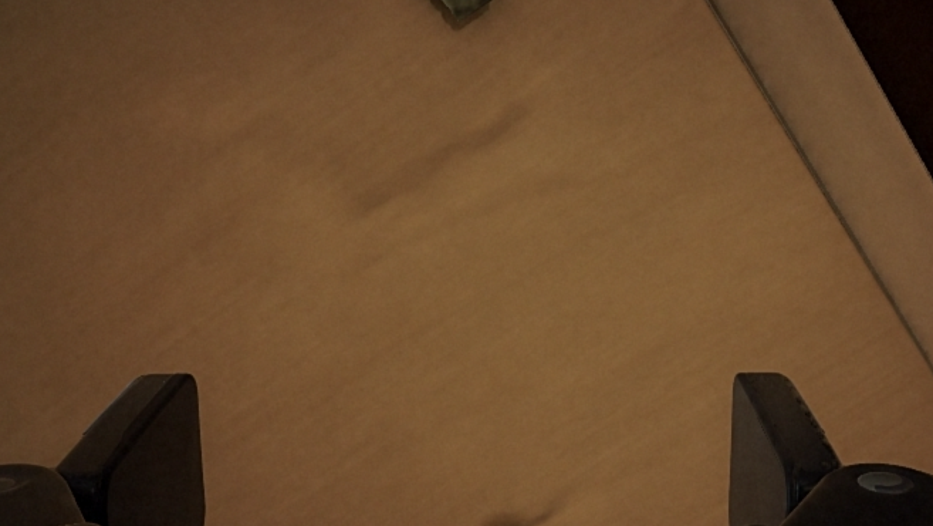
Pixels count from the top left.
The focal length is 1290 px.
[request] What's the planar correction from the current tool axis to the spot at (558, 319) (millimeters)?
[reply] Right by 13 mm, down by 10 mm
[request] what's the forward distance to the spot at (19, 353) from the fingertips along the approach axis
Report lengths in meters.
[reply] 0.088 m
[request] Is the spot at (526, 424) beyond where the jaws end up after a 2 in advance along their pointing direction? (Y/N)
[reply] Y
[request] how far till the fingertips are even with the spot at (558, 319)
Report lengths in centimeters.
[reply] 9.3 cm
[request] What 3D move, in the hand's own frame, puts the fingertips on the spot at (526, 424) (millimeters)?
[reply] Right by 6 mm, down by 34 mm, forward by 96 mm
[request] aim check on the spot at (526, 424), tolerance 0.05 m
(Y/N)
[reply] Y
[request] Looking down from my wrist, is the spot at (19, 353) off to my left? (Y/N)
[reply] Y
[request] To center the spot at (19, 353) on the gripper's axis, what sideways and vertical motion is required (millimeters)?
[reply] Left by 95 mm, down by 16 mm
